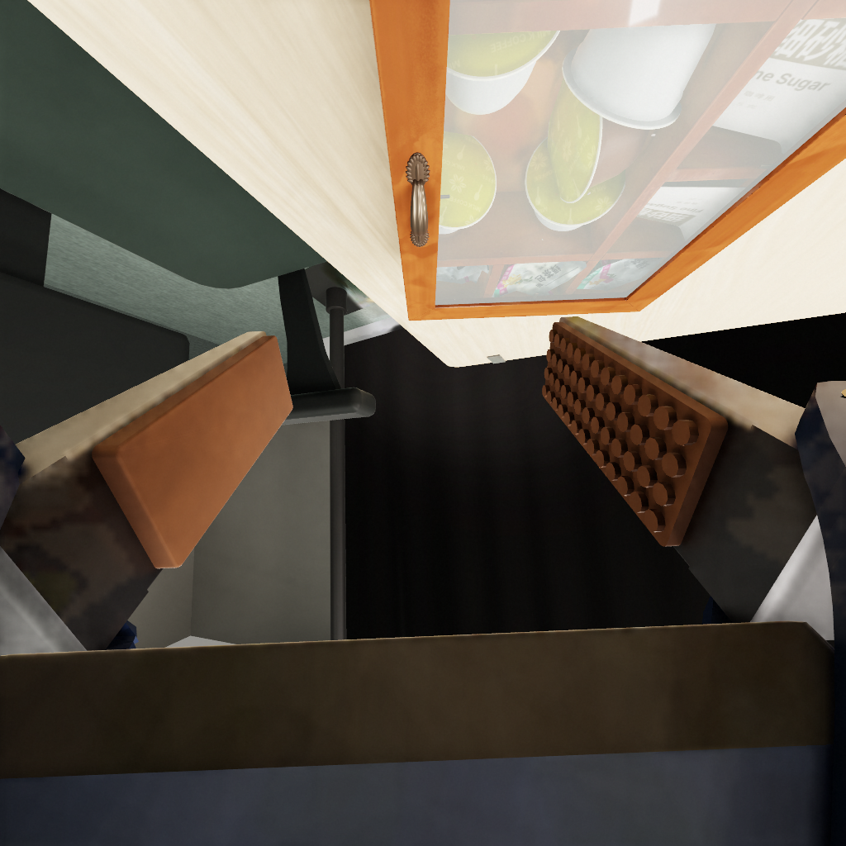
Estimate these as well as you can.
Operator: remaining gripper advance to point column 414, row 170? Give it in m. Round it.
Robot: approx. 0.08 metres
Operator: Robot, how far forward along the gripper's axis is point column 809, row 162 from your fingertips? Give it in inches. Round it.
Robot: approx. 3 inches
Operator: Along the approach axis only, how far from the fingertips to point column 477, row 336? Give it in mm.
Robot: approx. 403 millimetres
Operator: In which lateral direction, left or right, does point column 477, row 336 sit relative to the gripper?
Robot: right
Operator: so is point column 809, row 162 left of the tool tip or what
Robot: no
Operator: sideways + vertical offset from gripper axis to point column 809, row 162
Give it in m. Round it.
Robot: right 0.17 metres, then up 0.06 metres
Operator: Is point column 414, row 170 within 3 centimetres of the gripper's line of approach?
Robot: no
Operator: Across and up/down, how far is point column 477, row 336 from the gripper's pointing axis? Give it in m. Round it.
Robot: right 0.09 metres, then down 0.10 metres
